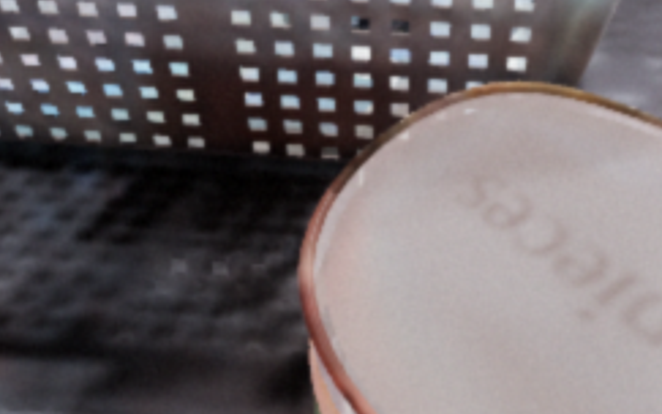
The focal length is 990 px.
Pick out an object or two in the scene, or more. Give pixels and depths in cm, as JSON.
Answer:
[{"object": "white basket", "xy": [121, 1], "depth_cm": 31.4}]

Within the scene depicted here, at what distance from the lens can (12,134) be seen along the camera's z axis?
0.370 meters

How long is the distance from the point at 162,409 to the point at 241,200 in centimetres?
9.5

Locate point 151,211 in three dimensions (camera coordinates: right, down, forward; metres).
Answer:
(-0.061, 0.001, 0.348)

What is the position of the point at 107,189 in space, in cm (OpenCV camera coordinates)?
(-7.8, -0.6, 35.9)

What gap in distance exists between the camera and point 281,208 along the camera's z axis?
1.141ft

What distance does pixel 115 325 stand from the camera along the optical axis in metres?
0.305

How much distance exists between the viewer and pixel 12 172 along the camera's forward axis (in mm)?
367

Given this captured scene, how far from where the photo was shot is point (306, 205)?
0.349m

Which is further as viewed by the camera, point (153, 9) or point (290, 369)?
point (153, 9)

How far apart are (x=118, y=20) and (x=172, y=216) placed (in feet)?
0.224

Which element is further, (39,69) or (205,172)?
(205,172)

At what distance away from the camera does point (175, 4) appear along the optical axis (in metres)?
0.312

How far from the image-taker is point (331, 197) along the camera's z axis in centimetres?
26.2

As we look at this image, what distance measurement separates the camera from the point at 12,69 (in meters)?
0.344

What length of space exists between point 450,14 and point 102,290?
13.8cm

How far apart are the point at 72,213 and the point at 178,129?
46 mm
